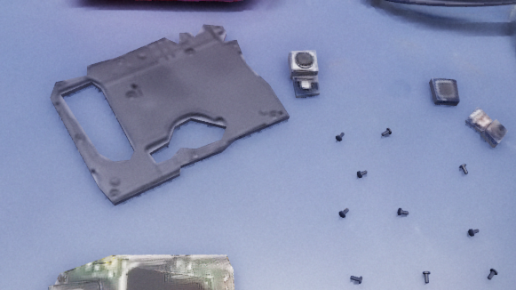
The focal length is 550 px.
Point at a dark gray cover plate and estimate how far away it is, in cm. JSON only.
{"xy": [149, 84], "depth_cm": 17.5}
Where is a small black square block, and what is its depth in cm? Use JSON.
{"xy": [439, 89], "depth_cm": 19.2}
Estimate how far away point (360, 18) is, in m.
0.208
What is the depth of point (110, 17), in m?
0.190
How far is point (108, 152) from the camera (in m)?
0.164
